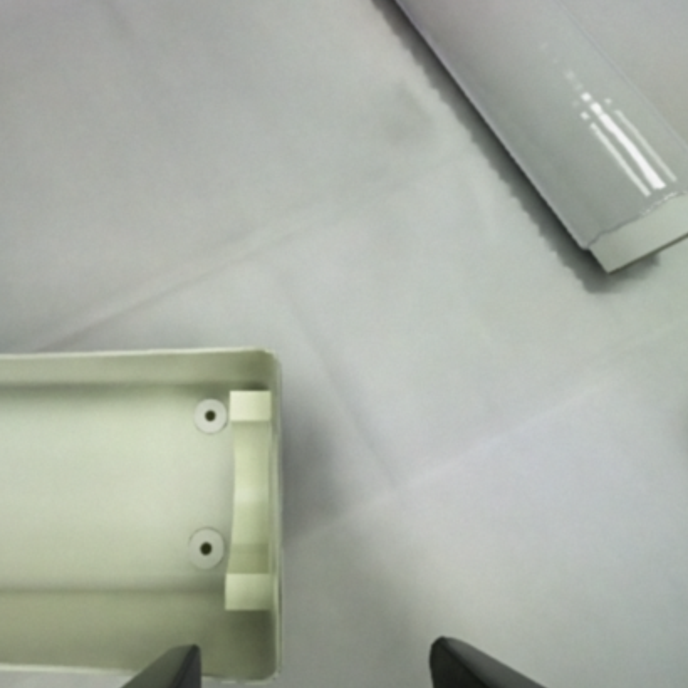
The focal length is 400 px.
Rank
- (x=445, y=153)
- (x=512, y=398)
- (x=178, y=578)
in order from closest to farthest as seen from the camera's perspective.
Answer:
(x=178, y=578), (x=512, y=398), (x=445, y=153)

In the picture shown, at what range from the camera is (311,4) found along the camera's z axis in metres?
0.234

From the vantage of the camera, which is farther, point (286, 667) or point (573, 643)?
point (573, 643)

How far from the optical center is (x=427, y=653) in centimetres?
16.9

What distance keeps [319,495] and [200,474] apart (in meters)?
0.052

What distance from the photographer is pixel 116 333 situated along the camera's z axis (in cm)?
17.3

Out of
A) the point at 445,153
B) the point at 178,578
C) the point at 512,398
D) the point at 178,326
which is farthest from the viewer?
the point at 445,153

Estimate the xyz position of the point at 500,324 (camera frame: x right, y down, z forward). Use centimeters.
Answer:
(7.0, -1.0, 20.7)

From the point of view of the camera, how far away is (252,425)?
13.7 cm

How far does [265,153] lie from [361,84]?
6.8cm

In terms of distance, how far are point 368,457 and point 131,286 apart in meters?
0.136

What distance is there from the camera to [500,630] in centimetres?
17.7

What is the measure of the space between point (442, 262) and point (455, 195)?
38 mm

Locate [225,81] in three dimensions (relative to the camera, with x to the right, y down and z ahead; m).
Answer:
(-0.067, -0.146, 0.213)

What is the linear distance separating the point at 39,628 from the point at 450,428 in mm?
167

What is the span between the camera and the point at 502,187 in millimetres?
225

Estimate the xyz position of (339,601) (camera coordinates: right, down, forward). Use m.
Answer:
(-0.004, 0.104, 0.167)

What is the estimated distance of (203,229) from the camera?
19.2 cm

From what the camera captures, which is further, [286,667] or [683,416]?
[683,416]

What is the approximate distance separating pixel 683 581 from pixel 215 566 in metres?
0.190

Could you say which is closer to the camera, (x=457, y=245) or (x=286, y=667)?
(x=286, y=667)

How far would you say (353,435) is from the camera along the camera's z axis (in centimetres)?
18.3

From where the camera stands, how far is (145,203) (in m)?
0.190
